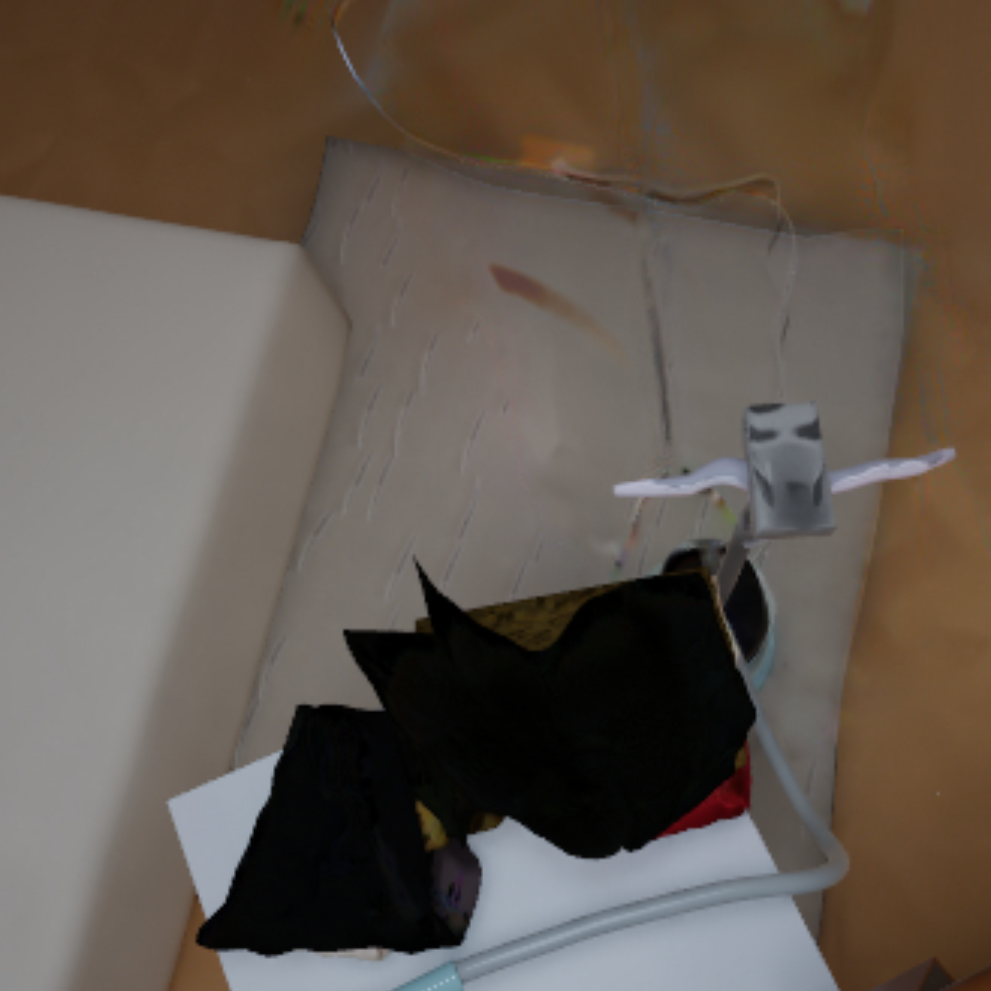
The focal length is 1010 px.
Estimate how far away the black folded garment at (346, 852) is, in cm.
109.6
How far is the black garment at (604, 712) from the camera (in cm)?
99.9
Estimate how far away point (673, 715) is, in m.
1.014
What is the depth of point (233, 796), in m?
1.164
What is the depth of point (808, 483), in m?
1.173
